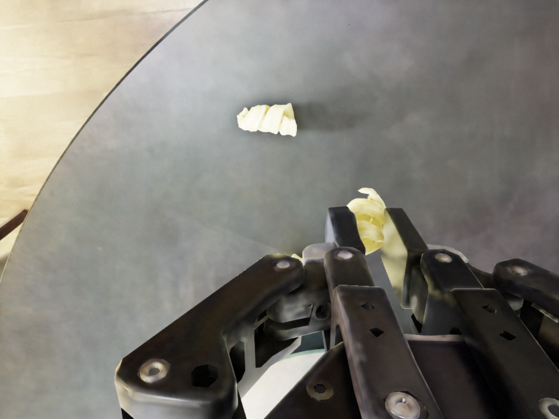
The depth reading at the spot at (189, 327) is 9.4 centimetres.
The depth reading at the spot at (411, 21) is 22.8 centimetres.
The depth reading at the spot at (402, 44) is 23.2 centimetres.
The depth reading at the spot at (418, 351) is 9.1 centimetres.
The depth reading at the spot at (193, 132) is 25.5 centimetres.
